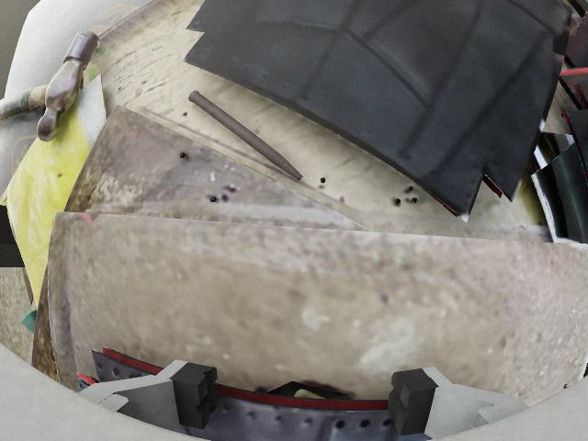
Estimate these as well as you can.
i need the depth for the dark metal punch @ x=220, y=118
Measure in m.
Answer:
~0.143m
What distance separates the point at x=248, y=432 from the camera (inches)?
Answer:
~3.0in
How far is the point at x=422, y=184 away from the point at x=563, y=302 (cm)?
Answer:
~11.5cm
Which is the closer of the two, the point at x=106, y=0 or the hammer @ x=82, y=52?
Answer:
the hammer @ x=82, y=52
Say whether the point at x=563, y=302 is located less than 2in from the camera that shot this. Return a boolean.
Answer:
false
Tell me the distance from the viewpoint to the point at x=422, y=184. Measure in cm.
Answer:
~10.6cm
